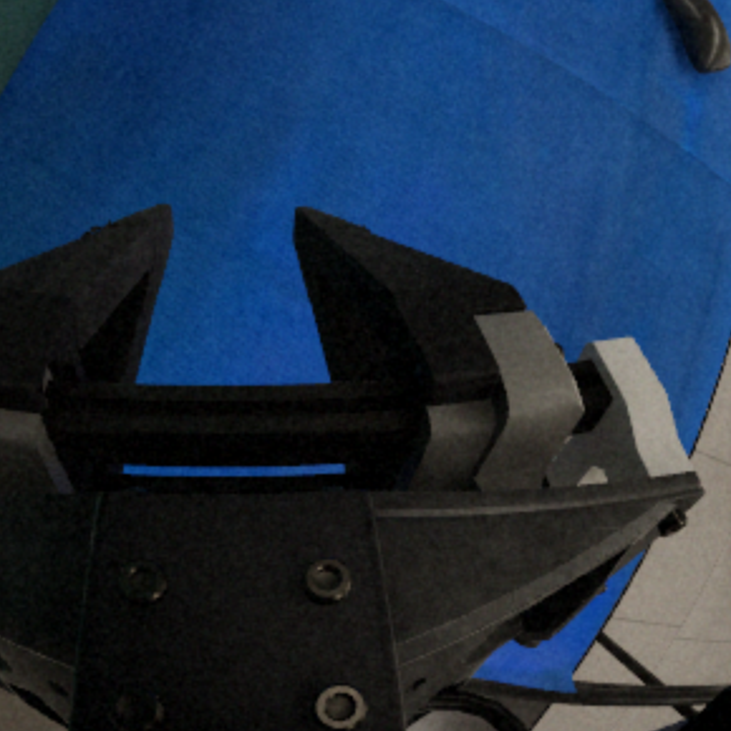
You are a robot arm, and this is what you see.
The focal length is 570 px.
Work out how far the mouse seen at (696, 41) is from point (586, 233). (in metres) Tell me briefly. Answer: The real-world distance between the mouse seen at (696, 41) and point (586, 233) is approximately 0.24 m.
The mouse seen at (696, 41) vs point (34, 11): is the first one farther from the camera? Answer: Yep
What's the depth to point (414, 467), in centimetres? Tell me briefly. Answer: In this image, the depth of point (414, 467) is roughly 9 cm.
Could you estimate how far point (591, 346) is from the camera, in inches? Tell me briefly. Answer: From the viewpoint of this photo, point (591, 346) is 4 in away.
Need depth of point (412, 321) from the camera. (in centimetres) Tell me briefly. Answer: Point (412, 321) lies at roughly 9 cm from the camera.
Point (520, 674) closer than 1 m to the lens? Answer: Yep
